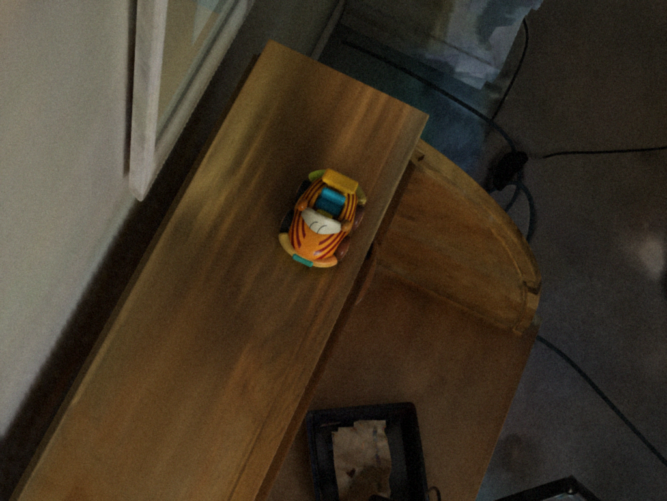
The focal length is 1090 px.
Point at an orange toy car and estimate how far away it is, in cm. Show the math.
Pixel: (324, 201)
Endpoints: (301, 262), (344, 175)
Size in pixels = sqrt((344 - 301)^2 + (262 - 175)^2) = 97 px
True size ≈ 11.5 cm
Depth = focal length * true size / size in pixels = 1090 * 11.5 / 97 = 129.2 cm
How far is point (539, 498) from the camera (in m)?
1.459
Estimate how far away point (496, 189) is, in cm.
273.7
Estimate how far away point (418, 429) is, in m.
1.652
